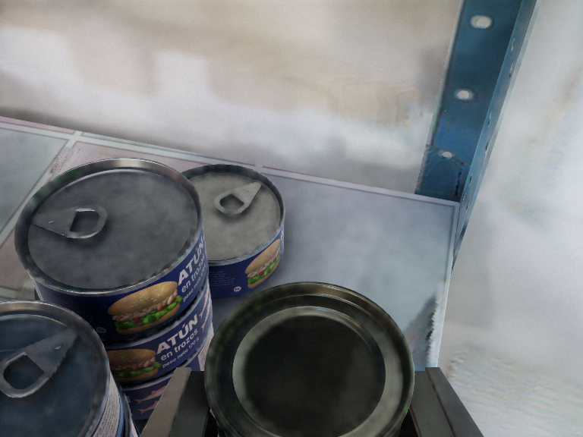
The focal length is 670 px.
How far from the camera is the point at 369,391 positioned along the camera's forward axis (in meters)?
0.18

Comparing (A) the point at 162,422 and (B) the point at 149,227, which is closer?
(A) the point at 162,422

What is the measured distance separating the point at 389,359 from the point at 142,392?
0.21 meters

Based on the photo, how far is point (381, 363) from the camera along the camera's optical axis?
0.18 m

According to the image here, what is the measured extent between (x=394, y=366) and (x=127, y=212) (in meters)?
0.19

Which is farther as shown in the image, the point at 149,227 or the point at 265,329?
the point at 149,227

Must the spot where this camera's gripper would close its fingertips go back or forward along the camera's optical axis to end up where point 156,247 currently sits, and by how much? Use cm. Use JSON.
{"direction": "forward", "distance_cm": 11.5}

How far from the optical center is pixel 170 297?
12.39 inches

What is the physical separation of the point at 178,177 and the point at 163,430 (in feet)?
0.65

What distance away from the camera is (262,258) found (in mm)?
417

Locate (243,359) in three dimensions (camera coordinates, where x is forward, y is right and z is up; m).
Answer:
(0.183, -0.013, -0.038)

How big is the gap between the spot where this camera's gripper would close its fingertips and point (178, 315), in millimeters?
147

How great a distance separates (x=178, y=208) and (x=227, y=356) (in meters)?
0.16

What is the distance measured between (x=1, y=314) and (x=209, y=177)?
7.65 inches

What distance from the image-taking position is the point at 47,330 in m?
0.28

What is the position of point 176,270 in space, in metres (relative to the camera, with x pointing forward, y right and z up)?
(0.307, -0.052, -0.024)

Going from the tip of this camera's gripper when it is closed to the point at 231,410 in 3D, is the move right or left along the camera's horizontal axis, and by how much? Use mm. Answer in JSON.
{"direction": "left", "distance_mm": 20}

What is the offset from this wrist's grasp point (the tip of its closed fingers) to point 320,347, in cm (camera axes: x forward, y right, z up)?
(-1.4, 0.3, 1.7)

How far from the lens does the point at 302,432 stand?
0.17m

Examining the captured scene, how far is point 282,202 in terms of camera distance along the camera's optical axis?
0.43 metres

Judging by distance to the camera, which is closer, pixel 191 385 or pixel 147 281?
pixel 191 385

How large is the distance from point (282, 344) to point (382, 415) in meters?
0.03

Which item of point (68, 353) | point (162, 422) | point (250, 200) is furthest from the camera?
point (250, 200)

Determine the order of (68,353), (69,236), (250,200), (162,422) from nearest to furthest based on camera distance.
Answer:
(162,422), (68,353), (69,236), (250,200)

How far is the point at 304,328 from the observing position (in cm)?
19.0

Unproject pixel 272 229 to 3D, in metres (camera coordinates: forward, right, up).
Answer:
(0.424, -0.012, -0.007)

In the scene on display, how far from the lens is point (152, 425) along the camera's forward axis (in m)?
0.16
